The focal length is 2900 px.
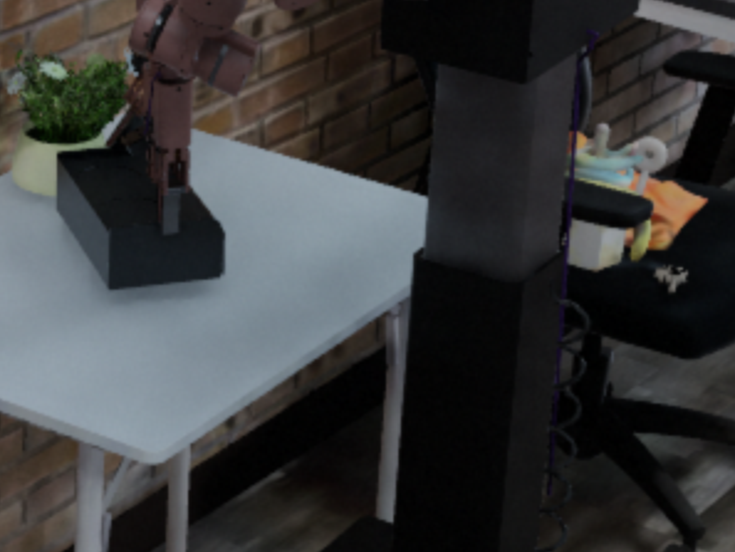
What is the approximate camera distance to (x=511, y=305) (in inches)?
129.11

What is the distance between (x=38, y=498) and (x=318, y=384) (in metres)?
0.727

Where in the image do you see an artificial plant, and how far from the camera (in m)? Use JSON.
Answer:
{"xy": [68, 95], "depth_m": 3.735}

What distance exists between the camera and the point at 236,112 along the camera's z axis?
432.5 cm

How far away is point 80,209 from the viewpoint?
140.89 inches

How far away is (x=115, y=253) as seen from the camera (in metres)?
3.472

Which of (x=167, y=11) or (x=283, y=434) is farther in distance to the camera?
(x=283, y=434)

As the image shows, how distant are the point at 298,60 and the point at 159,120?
1.068 metres

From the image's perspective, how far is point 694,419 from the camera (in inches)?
184.26

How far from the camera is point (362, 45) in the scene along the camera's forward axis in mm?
4576

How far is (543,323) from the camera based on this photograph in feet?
11.016

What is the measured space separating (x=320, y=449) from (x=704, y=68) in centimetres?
88.0

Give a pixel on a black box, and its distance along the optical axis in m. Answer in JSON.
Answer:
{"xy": [129, 226], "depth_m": 3.464}

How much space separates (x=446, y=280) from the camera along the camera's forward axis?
10.853 feet

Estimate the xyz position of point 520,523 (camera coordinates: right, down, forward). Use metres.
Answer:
(0.183, 0.295, 3.463)

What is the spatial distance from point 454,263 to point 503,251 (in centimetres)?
6.8

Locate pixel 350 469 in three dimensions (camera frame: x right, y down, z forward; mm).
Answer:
(-28, 315, 4733)
